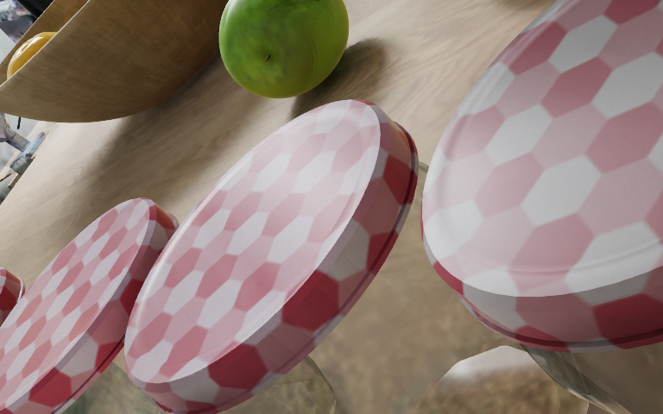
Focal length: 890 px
A string stretched from the point at (137,334) to the point at (616,259) would measure 132 mm.
Of the point at (112,277) and the point at (616,259), the one in front from the camera's view is the point at (616,259).
Between the point at (137,334) and the point at (604,20), the object deeper in the scene is the point at (137,334).
Measured in 3D, the distance from the point at (604,20) to the point at (112,277) is 160 mm.
Comparing the point at (244,245) with the point at (615,323), the nearer to the camera is the point at (615,323).
The range from the camera to the point at (568,73) is 156 mm.
distance from the point at (244,245) to the point at (615,323) is roughly 107 mm
